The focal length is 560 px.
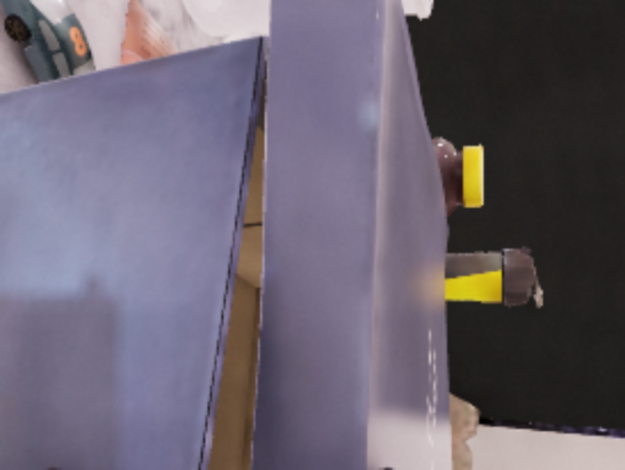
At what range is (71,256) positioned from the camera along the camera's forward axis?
0.505 feet

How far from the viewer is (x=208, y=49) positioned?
16.7 cm

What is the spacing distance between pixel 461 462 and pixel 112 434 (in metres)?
0.847

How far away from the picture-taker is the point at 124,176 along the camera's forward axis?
158 millimetres

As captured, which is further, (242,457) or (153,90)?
(242,457)

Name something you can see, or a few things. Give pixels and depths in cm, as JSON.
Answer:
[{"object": "small teal toy car", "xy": [49, 12], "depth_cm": 21.5}]

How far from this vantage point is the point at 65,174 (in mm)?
168

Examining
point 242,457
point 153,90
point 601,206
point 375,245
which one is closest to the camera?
point 375,245

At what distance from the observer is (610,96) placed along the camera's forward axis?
1.105 m

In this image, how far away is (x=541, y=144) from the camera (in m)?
1.098

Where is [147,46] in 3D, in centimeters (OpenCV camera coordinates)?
(-8.9, -10.0, 30.2)

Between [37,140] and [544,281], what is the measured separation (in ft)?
3.157

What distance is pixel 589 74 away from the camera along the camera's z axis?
3.703 feet

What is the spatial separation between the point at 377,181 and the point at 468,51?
116.0cm

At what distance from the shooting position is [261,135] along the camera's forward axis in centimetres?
22.0

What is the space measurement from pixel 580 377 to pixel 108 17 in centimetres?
90.9

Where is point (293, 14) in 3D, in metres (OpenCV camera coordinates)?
(-0.006, -0.053, 0.142)

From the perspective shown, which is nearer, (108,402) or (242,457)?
(108,402)
